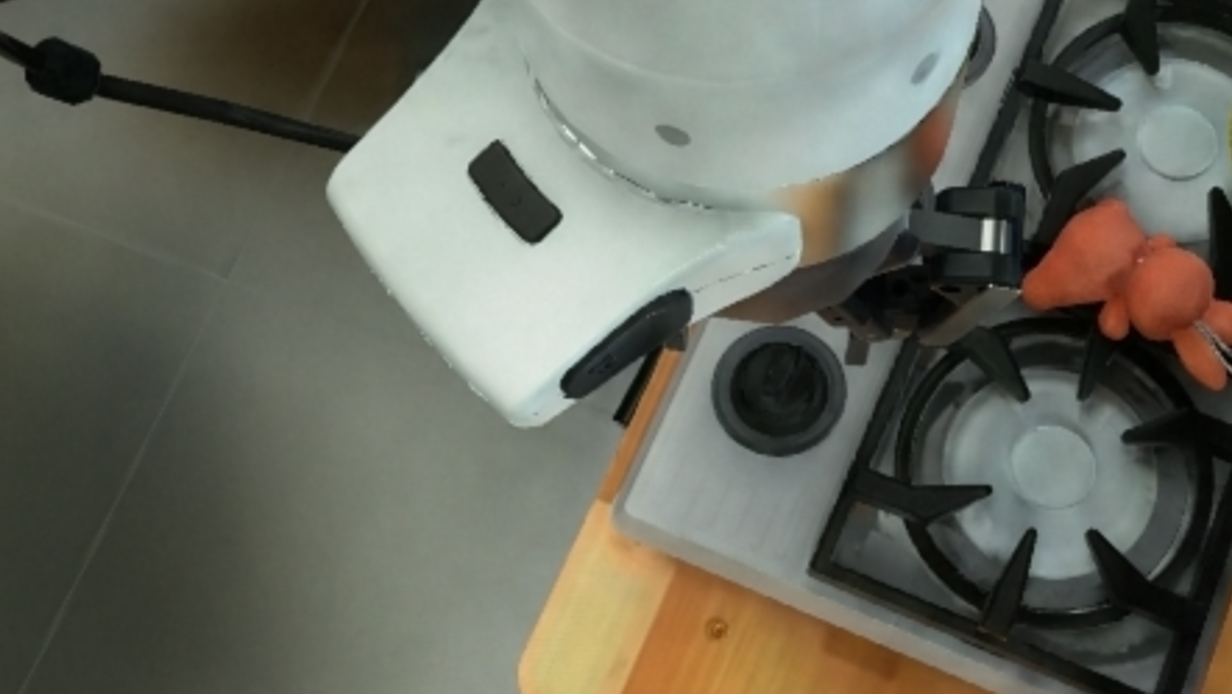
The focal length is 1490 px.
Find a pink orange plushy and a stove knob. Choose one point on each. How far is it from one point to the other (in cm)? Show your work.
Pink orange plushy: at (1155, 266), depth ≈ 52.7 cm
Stove knob: at (795, 383), depth ≈ 54.3 cm
Gap in the image plane ≈ 13.4 cm
Depth gap = 54.3 − 52.7 = 1.6 cm
Straight-line distance = √(gap in the image plane² + depth gap²) = √(13.4² + 1.6²) = 13.5 cm
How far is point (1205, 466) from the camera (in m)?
0.540
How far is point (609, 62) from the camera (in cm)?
23.5
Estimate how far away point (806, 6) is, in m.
0.205
